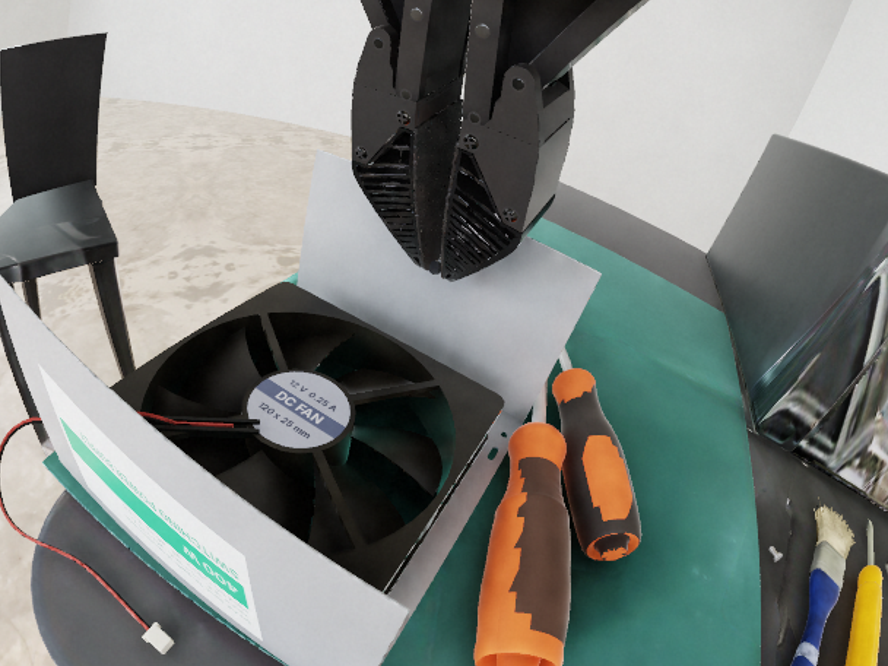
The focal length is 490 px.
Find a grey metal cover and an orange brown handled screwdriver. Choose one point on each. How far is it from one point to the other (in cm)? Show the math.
Grey metal cover: at (184, 497), depth ≈ 8.1 cm
Orange brown handled screwdriver: at (507, 652), depth ≈ 12.5 cm
Offset across the image ≈ 8.4 cm
Depth offset = 12.5 - 8.1 = 4.4 cm
Total distance = sqrt(offset across the image^2 + depth offset^2) = sqrt(8.4^2 + 4.4^2) = 9.5 cm
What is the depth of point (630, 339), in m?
0.337
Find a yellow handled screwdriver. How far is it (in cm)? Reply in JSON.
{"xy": [869, 618], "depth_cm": 18.6}
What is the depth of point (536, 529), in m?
0.157
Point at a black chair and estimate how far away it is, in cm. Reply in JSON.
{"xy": [51, 135], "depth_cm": 68.6}
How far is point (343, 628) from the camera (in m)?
0.081
